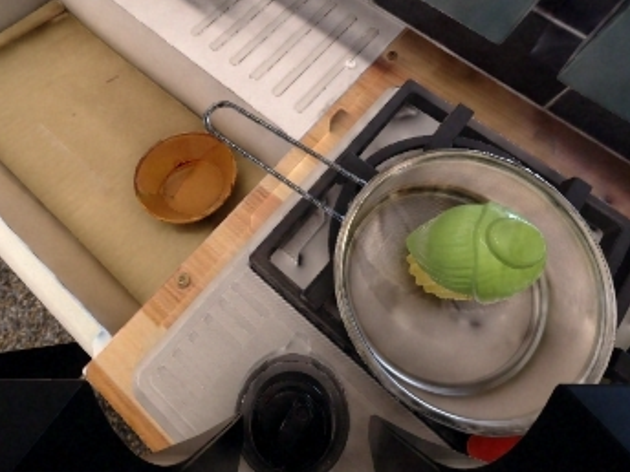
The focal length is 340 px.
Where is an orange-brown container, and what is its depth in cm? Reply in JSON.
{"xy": [171, 171], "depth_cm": 29.4}
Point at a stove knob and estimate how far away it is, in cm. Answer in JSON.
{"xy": [306, 416], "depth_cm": 12.9}
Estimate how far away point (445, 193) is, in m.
0.159
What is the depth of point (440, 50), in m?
0.226
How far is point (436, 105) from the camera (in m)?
0.187
